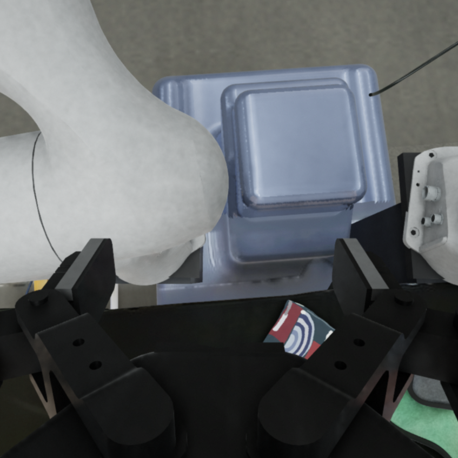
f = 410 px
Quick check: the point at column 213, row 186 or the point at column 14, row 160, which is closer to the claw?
The point at column 213, row 186

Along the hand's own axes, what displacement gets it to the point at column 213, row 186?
Left by 0.9 cm / down by 1.6 cm / forward by 13.0 cm

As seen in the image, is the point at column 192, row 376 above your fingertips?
No

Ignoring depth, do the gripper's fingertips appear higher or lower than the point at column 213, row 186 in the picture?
Lower

